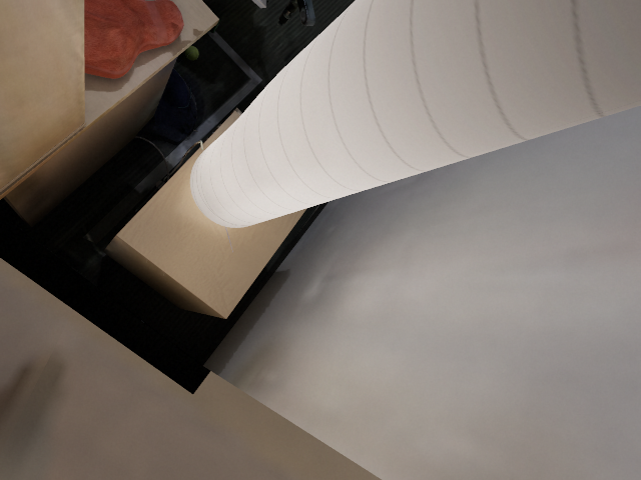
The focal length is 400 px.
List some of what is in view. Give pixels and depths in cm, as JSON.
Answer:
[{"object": "rucksack", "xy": [182, 114], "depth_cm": 185.0}]

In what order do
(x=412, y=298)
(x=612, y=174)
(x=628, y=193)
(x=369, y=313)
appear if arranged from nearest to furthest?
(x=628, y=193) < (x=612, y=174) < (x=412, y=298) < (x=369, y=313)

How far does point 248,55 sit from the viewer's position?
2.163 metres

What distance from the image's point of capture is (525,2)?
1.000ft

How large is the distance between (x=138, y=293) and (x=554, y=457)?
165.6 centimetres

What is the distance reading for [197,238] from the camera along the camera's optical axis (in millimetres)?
1229

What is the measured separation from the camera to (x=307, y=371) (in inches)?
44.74

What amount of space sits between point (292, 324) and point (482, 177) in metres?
0.795

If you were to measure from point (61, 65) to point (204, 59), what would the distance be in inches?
57.69

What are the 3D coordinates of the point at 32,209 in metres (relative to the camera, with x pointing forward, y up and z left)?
(1.383, 0.105, 0.994)

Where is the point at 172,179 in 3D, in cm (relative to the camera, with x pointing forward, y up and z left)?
(120.7, 18.3, 44.5)

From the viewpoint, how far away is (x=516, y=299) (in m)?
0.785

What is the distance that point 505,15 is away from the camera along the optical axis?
0.319 meters

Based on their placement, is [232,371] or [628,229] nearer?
[628,229]

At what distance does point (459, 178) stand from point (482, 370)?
75.3 centimetres

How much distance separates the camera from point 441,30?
36.5cm

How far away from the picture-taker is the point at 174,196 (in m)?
1.205

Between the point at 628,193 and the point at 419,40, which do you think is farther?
the point at 628,193
